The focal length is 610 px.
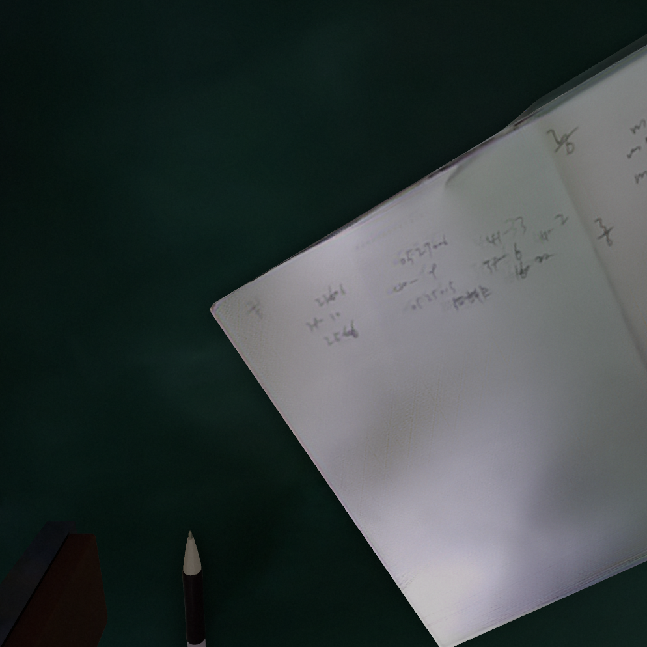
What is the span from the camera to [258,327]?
9.46 inches

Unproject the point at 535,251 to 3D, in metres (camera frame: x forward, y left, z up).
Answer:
(0.233, -0.081, 0.028)

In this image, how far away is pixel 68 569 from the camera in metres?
0.073

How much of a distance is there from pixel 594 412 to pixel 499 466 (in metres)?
0.045

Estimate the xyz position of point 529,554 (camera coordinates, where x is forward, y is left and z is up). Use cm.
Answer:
(27.4, -9.2, -10.3)

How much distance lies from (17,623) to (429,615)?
0.833ft

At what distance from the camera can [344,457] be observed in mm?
258

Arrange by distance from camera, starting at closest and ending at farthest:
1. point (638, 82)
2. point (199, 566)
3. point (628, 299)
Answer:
point (638, 82), point (628, 299), point (199, 566)

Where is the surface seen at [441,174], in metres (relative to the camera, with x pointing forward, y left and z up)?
(0.224, -0.043, 0.055)

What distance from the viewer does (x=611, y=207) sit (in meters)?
0.229

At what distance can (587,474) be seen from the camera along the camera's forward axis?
262 mm

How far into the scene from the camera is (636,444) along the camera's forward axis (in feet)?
0.848

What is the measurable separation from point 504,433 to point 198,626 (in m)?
0.163

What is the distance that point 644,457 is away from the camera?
260 millimetres

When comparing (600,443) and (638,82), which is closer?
(638,82)

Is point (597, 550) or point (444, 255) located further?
point (597, 550)

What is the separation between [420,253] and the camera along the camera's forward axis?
0.233 m

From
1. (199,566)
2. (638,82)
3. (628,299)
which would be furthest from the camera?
(199,566)

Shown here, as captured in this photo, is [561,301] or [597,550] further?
[597,550]

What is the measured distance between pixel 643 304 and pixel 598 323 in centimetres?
1.8

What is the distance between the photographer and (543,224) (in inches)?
9.06

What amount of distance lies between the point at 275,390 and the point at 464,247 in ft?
0.308

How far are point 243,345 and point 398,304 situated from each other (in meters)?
0.064
